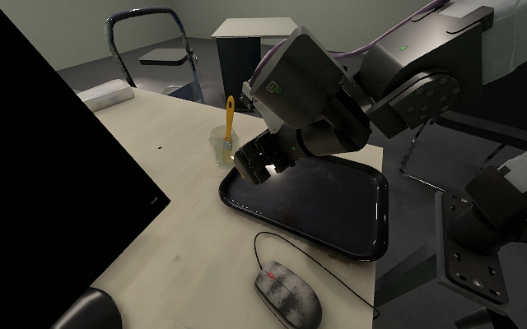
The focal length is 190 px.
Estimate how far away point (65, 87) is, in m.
0.218
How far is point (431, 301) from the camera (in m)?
0.888
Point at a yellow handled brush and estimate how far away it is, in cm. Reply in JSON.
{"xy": [230, 113], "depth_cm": 44.0}
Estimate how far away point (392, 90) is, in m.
0.149
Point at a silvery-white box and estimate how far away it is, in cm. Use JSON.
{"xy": [112, 88], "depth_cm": 76.9}
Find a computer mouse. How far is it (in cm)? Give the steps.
Location: (270, 287)
Endpoints: (274, 314), (306, 282)
Size in the image = sqrt((306 - 274)**2 + (314 - 282)**2) = 45 px
True size ~ 6.3 cm
Depth = focal length * true size / size in the image = 190 * 6.3 / 45 = 26.6 cm
